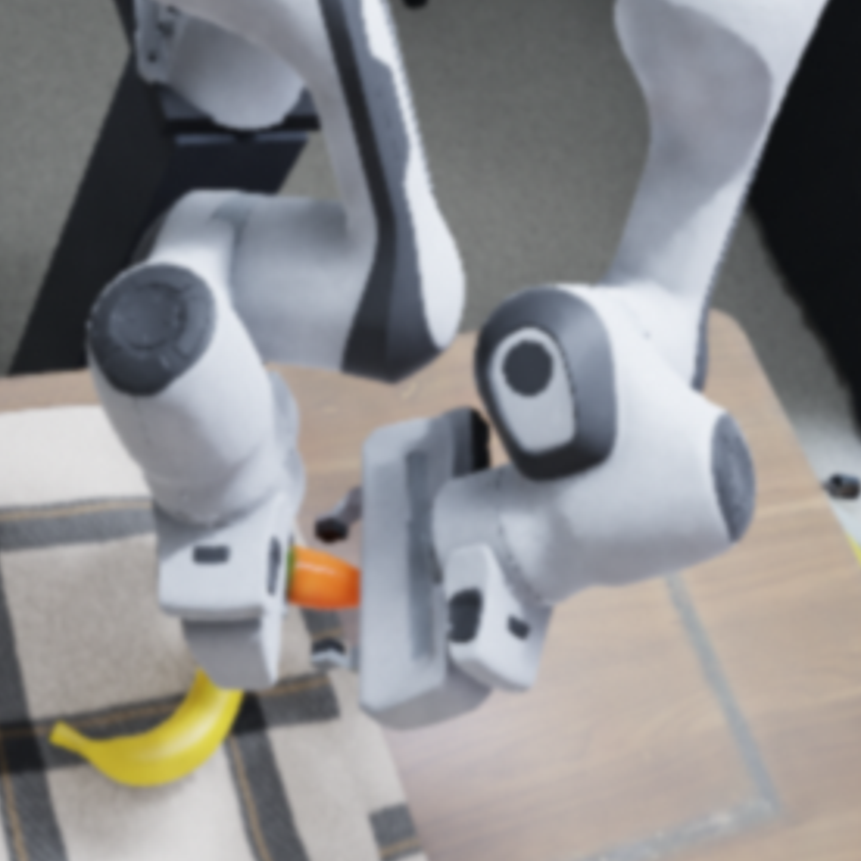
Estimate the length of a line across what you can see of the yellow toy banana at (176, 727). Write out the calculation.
Actual size ≈ 11.1 cm
Edges: (91, 761), (239, 703)
Size in the image = √((239 − 91)² + (761 − 703)²) = 159 px
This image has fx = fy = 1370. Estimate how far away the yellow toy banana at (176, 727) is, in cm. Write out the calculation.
Distance from the camera = focal length × actual size / size in the image = 1370 × 11.1 / 159 = 95.6 cm
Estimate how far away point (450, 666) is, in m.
0.795
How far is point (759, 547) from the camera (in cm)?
125.0
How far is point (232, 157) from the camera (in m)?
1.323
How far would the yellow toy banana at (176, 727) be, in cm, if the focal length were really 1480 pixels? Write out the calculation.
Distance from the camera = focal length × actual size / size in the image = 1480 × 11.1 / 159 = 103.3 cm
